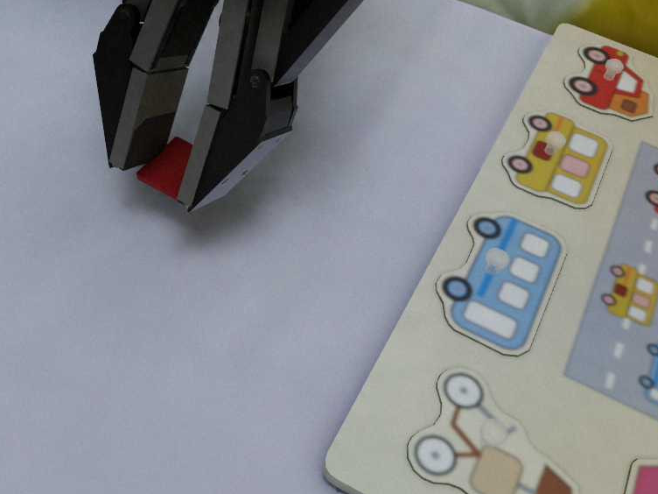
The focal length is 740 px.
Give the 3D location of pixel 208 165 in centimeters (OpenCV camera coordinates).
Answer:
(-4.1, -2.8, 25.4)

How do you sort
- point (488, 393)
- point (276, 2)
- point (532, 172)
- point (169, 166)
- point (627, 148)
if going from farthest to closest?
1. point (627, 148)
2. point (532, 172)
3. point (169, 166)
4. point (488, 393)
5. point (276, 2)

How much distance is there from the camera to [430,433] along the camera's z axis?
9.71 inches

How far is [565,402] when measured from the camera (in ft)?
0.862

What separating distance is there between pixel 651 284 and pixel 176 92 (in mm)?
204

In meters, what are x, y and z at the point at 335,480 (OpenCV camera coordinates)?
(0.002, 0.074, 0.234)

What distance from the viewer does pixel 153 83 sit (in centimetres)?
25.8

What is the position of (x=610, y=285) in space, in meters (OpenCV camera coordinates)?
(0.114, 0.016, 0.300)

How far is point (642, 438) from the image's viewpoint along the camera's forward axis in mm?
258

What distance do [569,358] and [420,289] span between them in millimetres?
60

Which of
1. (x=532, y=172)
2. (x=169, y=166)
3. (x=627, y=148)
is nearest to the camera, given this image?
(x=169, y=166)

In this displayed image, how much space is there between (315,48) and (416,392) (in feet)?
0.397

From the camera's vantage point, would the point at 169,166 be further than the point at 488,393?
Yes

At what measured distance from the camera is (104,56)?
25.6cm

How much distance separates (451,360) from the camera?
0.267m

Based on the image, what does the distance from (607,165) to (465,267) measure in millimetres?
103

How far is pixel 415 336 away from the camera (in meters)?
0.271

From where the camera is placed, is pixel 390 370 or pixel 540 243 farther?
pixel 540 243

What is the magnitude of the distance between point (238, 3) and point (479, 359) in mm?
148

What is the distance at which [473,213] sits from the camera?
315mm

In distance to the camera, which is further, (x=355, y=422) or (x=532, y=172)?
(x=532, y=172)

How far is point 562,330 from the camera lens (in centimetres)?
28.2

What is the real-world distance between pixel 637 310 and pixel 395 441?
4.66 inches
